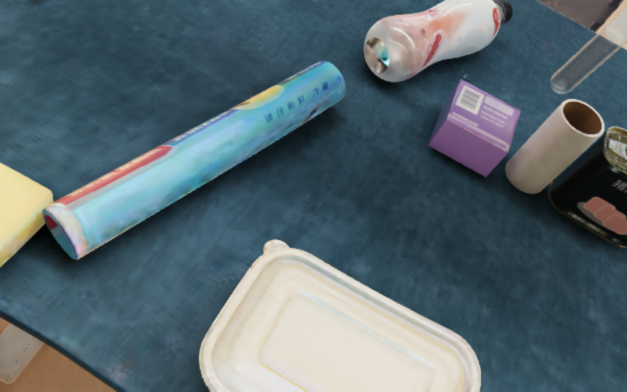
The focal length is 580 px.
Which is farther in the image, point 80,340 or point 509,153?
point 509,153

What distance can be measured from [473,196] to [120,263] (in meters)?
0.342

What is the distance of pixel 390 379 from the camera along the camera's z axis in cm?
39.7

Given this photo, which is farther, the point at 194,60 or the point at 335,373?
the point at 194,60

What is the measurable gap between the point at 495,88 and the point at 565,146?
0.163 metres

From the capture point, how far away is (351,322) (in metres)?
0.412

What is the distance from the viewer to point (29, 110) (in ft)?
1.629

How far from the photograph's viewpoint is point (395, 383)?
15.59 inches

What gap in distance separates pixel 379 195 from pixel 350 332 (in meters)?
0.176

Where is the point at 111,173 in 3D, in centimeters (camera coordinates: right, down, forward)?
(-15.5, -1.7, 44.3)

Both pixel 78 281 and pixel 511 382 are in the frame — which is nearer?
pixel 78 281

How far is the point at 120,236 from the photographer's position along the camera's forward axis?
45.8cm

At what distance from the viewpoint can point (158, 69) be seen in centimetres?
56.0

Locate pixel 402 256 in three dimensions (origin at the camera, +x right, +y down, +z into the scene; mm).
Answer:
(80, 54, 521)

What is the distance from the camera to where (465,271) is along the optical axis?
530mm

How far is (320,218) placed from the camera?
51.9 centimetres

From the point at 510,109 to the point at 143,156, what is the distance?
0.373 m
